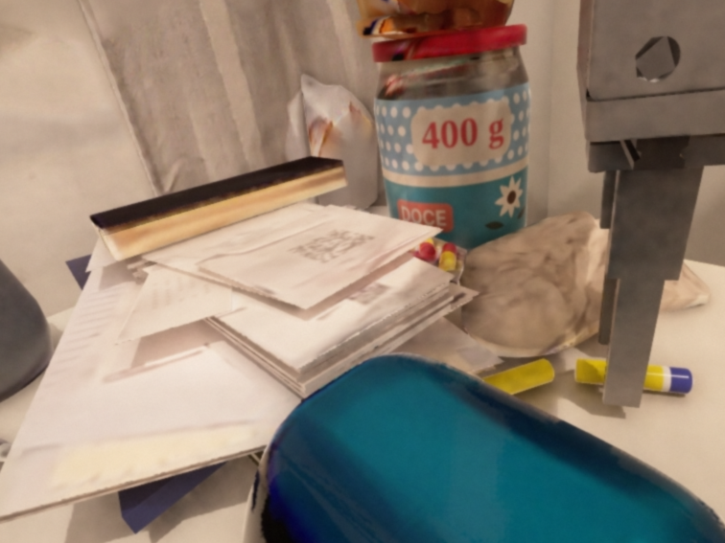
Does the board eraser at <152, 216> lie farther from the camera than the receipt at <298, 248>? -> Yes
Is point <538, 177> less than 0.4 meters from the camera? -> No
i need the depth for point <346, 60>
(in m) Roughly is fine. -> 0.37 meters
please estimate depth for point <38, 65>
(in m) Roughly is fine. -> 0.32 meters
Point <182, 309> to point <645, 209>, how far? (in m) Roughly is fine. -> 0.16 meters
